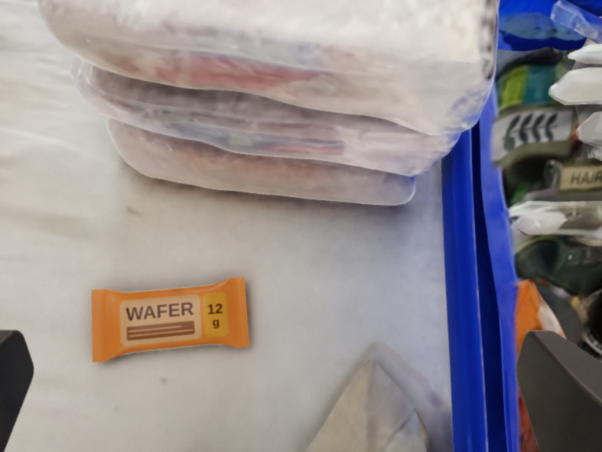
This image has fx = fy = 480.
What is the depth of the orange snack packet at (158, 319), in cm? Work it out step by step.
Physical size ~ 9.5 cm
Opposite edges: (91, 326), (246, 312)
Size in the image = sqrt((246 - 91)**2 + (326 - 312)**2) = 156 px
Distance = focal length * physical size / size in the image = 480 * 9.5 / 156 = 29.2 cm
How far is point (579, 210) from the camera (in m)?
0.277
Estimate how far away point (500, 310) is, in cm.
26.7
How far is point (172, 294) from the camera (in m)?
0.299
